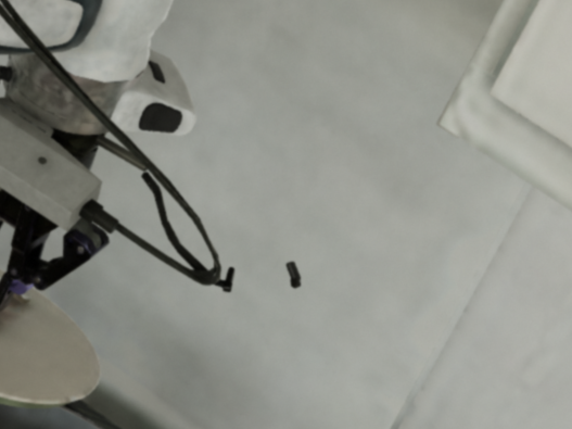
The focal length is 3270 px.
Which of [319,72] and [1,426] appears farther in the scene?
[319,72]

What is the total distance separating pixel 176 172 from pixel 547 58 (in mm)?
548

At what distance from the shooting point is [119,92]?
7.185 feet

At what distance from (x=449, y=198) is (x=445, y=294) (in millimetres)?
78

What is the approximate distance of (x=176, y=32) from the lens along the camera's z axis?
8.743ft

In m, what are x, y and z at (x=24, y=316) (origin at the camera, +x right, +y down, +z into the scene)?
(-0.189, 0.074, 2.371)

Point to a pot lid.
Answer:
(18, 339)

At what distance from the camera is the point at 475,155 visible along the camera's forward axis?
256.5cm

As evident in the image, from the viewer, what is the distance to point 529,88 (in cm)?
221.7

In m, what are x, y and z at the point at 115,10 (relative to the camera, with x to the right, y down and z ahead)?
(-0.111, -0.133, 2.139)

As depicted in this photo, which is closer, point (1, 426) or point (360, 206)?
point (1, 426)

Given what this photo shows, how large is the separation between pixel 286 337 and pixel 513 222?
21.6cm

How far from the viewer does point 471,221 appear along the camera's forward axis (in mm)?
2574

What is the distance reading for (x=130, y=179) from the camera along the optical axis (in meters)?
2.70

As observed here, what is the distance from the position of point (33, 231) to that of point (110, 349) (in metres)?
0.47

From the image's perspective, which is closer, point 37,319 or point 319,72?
point 37,319

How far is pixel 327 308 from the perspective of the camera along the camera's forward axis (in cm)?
263.9

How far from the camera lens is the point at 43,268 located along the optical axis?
89.67 inches
